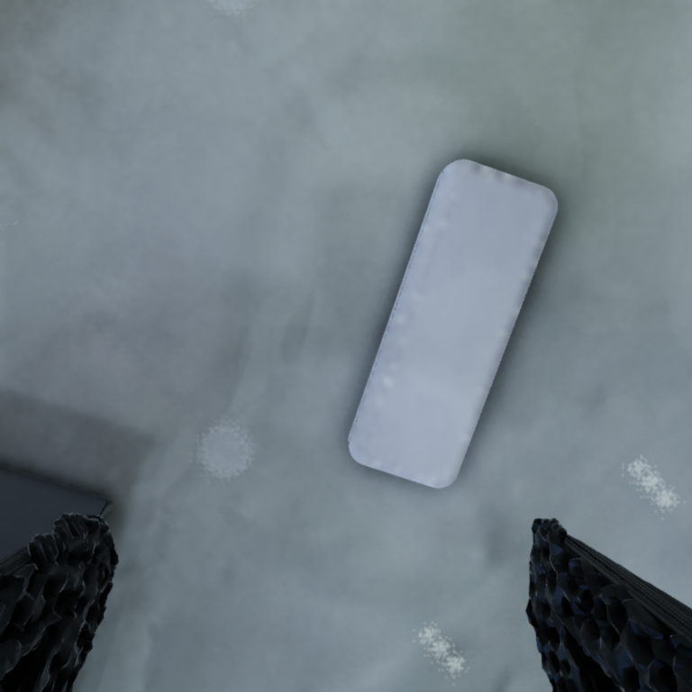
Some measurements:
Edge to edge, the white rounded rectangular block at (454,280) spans 1.9 inches.
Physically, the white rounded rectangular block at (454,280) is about 5.1 inches in length.
